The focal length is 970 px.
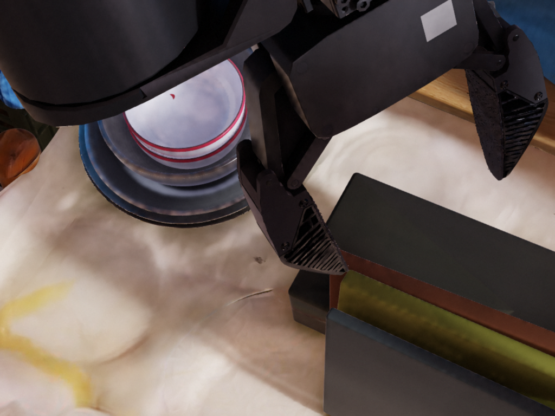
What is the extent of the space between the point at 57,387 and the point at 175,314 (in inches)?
3.69

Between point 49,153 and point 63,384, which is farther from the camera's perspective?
point 49,153

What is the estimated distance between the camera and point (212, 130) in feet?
2.271

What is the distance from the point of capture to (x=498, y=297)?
608 mm

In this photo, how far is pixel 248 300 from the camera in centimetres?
67.4

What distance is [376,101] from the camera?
15.31 inches

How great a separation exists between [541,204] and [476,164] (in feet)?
0.181

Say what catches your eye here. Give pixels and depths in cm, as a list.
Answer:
- book (522, 334): 51.4 cm

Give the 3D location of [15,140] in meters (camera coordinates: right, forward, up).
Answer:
(-0.191, 0.703, 0.050)

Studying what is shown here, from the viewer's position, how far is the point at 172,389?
650mm

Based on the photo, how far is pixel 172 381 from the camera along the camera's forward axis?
2.140 ft

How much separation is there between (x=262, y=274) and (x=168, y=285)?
0.068 metres

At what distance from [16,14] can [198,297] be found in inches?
15.89

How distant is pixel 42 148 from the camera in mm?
763

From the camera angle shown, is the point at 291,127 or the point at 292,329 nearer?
the point at 291,127

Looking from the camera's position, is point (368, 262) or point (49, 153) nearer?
point (368, 262)

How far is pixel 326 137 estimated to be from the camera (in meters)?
0.390

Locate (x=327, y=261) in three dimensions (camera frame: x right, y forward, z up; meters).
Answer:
(0.024, 0.465, -0.026)
